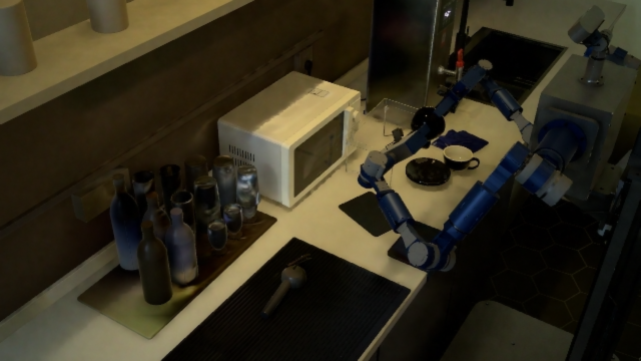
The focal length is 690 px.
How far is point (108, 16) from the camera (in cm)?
160.1
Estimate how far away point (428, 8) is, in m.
2.395
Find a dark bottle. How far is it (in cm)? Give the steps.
Pixel: (153, 277)
Opposite edges: (138, 264), (168, 260)
Span in the image = sqrt((168 - 138)**2 + (264 - 260)**2) = 30 px
Real span ~ 7.7 cm
Depth = focal length * real span / span in the image = 690 * 7.7 / 30 = 177.1 cm
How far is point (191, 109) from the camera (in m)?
2.154
